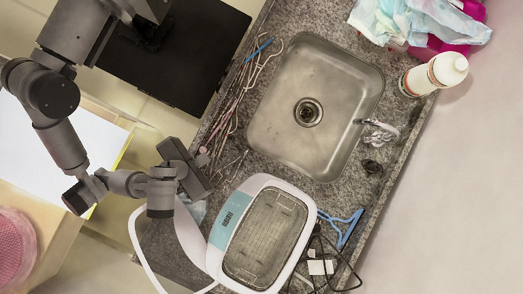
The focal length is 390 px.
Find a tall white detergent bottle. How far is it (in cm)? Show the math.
Pixel: (433, 75)
Edge pixels: (427, 63), (440, 88)
Apparent size = √((440 − 427)² + (88 − 63)²) = 28 px
Physical size ≈ 6.9 cm
Depth = focal length × physical size / apparent size = 390 × 6.9 / 28 = 96.1 cm
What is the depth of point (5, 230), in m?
1.034
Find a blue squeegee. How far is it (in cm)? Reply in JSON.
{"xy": [341, 247], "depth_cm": 111.5}
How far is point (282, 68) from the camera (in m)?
1.240
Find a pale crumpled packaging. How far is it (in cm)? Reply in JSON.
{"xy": [477, 28], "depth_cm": 99.7}
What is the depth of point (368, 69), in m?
1.185
